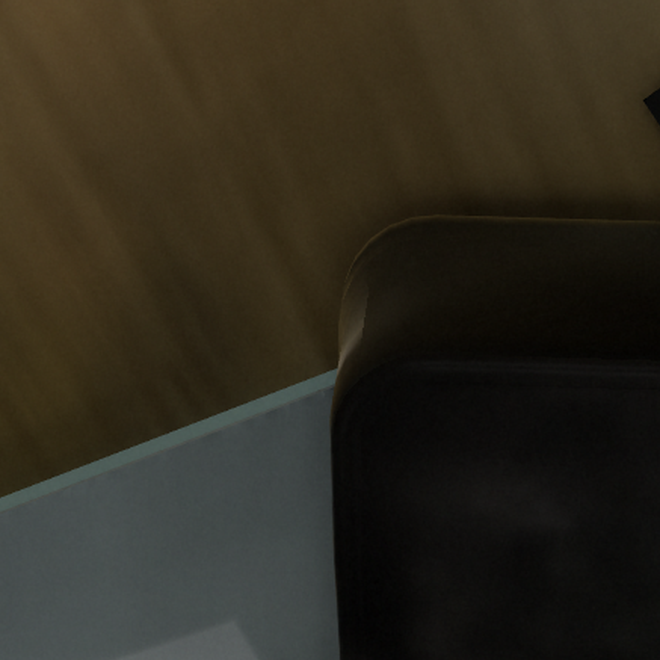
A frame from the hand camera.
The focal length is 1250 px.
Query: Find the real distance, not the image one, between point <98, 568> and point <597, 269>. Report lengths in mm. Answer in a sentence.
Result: It's about 68 millimeters.
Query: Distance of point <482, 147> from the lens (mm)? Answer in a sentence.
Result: Its depth is about 121 millimeters.
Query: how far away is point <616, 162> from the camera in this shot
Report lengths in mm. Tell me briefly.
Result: Maybe 121 millimeters.
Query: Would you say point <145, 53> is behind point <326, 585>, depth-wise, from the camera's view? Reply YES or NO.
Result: NO.
